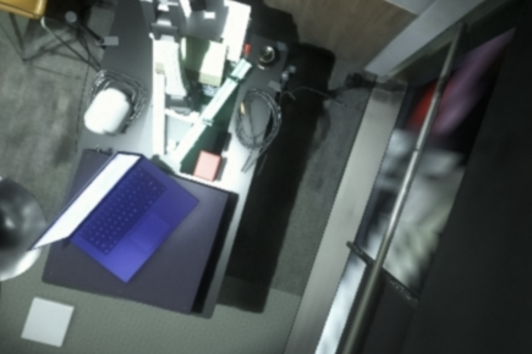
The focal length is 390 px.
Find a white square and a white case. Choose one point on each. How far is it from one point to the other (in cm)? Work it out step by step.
White square: at (65, 311), depth ≈ 224.0 cm
White case: at (110, 121), depth ≈ 125.0 cm
Difference in the image plane ≈ 121.6 cm
Depth difference = 224.0 − 125.0 = 99.0 cm
Total distance = √(difference in the image plane² + depth difference²) = √(121.6² + 99.0²) = 156.8 cm
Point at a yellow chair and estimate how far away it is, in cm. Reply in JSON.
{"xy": [34, 5], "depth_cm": 146.5}
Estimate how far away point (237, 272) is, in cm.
241.7
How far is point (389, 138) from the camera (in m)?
2.497
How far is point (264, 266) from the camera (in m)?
2.440
